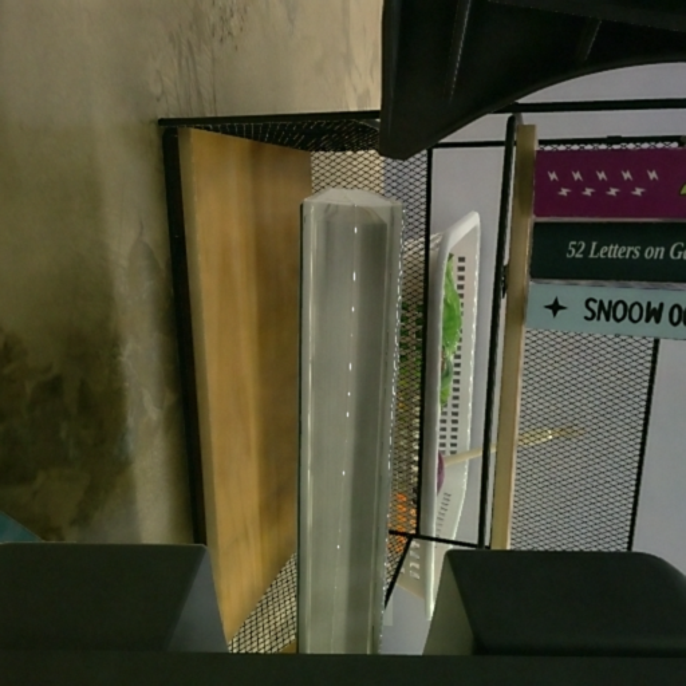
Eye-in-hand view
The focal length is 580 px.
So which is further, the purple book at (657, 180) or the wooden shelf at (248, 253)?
It would be the wooden shelf.

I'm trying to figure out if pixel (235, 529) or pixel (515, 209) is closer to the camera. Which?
The nearer one is pixel (515, 209).

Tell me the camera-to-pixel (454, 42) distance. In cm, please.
Depth: 18.4 centimeters.

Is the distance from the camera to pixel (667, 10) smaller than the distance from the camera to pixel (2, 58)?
yep

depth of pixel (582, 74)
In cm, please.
About 18.0 centimeters from the camera.

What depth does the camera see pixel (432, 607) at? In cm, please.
The camera is 50.8 centimeters from pixel (432, 607).

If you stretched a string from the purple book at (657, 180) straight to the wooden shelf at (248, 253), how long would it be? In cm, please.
About 20.6 centimeters, straight-line.

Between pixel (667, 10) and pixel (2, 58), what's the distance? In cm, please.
Approximately 20.2 centimeters.

